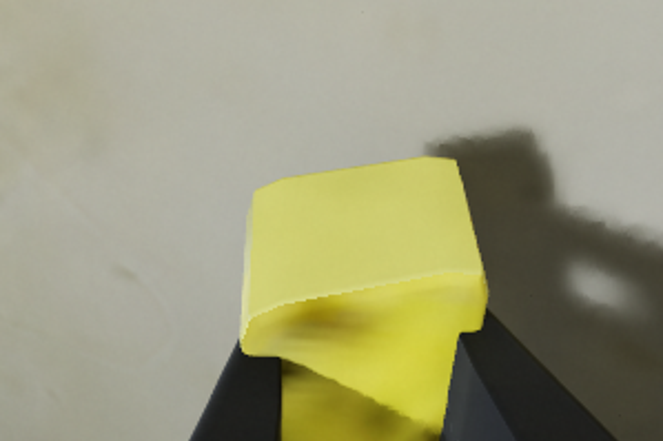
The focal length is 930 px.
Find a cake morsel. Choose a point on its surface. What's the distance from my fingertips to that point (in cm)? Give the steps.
Where the fingertips would meet: pixel (355, 348), depth ≈ 9.5 cm
Cake morsel: pixel (386, 275), depth ≈ 7.8 cm
Forward = object depth - fingertip depth = 7.8 - 9.5 = -1.7 cm
Right of the fingertips ≈ 0.1 cm
Down from the fingertips ≈ -0.9 cm
Straight-line distance = √(forward² + right² + down²) = √((-1.7)² + 0.1² + (-0.9)²) = 1.9 cm
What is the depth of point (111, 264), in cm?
25.4
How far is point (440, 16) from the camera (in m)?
0.176
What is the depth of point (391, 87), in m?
0.189
